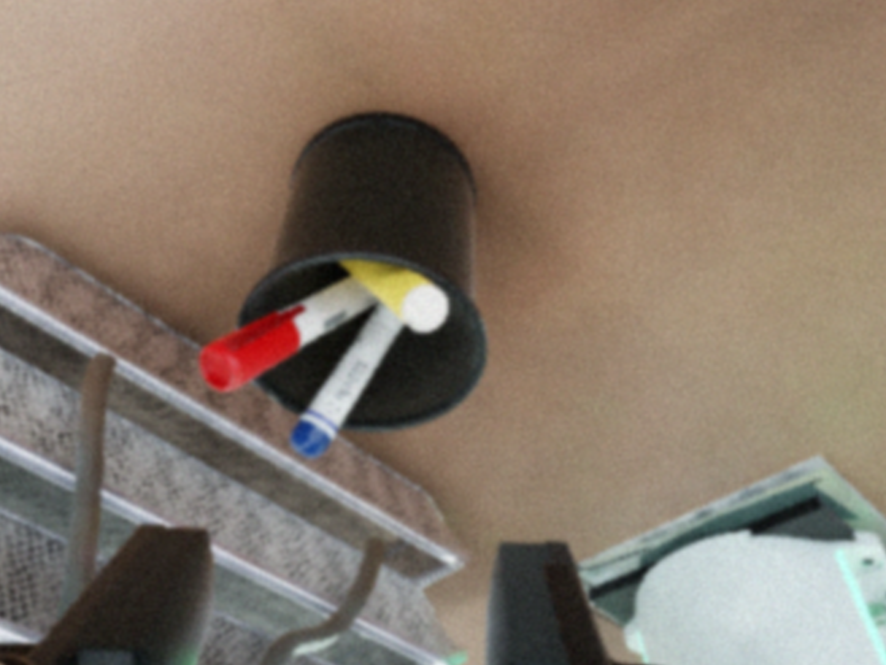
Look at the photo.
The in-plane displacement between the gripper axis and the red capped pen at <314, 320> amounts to 1.1 in left and 1.1 in up.
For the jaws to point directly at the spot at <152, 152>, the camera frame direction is up.
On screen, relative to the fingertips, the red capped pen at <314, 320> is higher.
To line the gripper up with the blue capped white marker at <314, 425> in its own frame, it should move 1.1 in left and 0.4 in down.
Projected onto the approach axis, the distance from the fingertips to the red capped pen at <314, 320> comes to 5.2 in.
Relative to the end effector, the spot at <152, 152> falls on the left.
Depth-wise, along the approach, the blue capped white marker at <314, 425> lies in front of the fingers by 5.2 in.
